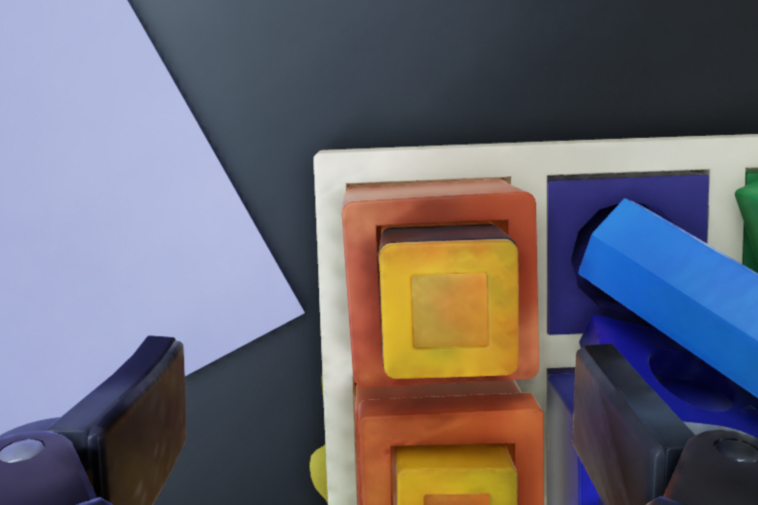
Image up/down needed from the gripper axis for the red block @ <514, 414> - Down.
alignment offset from the gripper's centerline to the point at <175, 192> - 72 mm to the left; 22 mm up.
the red block @ <514, 414> depth along approach from the fingertips - 54 mm.
forward reach from the gripper tips to the point at <175, 192> - 103 mm.
